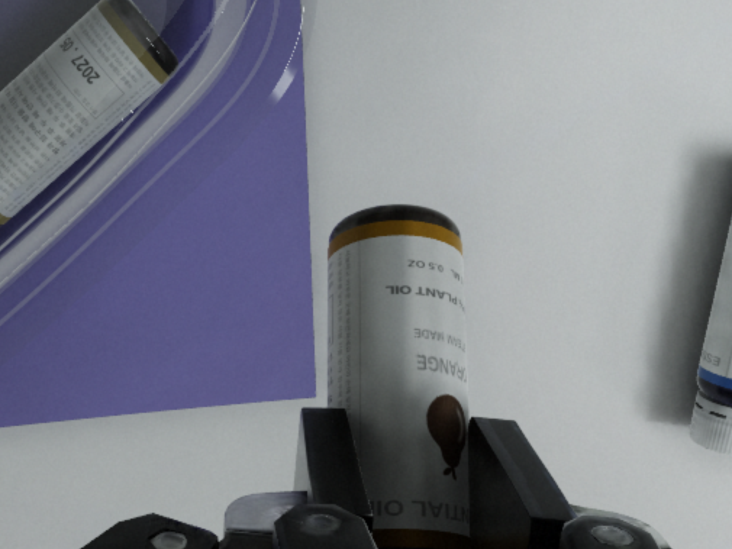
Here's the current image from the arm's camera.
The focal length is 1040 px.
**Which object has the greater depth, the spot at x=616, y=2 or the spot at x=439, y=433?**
spot at x=616, y=2

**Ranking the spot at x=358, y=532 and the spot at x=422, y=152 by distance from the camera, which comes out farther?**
spot at x=422, y=152

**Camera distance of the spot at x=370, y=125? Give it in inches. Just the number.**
11.1

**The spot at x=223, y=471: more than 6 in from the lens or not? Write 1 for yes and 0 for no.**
1

